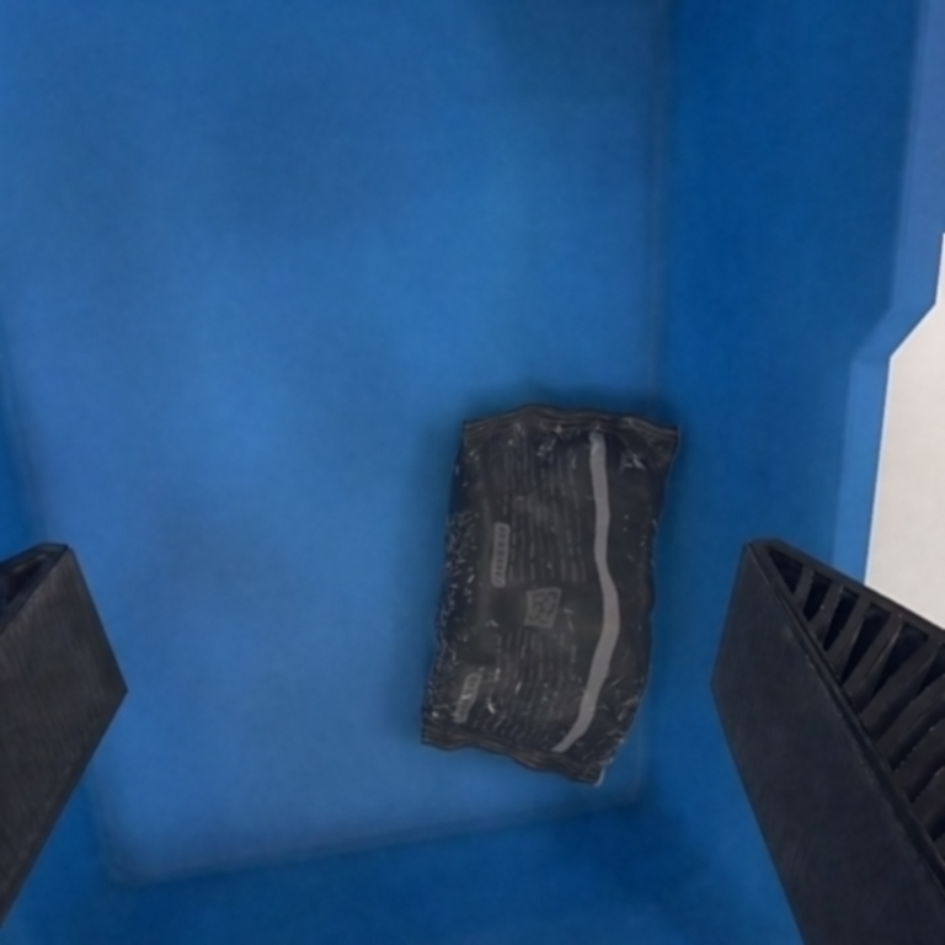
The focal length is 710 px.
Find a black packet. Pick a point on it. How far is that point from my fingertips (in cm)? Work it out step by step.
Where the fingertips would meet: at (421, 556), depth: about 10.2 cm
Black packet: at (582, 625), depth: about 20.9 cm
Ahead = object depth - fingertip depth = 20.9 - 10.2 = 10.7 cm
Right of the fingertips: about 4.0 cm
Down from the fingertips: about 3.3 cm
Straight-line distance = sqrt(ahead^2 + right^2 + down^2) = sqrt(10.7^2 + 4.0^2 + 3.3^2) = 11.9 cm
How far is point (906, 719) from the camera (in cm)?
6.4
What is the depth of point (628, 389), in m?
0.22
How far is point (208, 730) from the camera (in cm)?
22.6
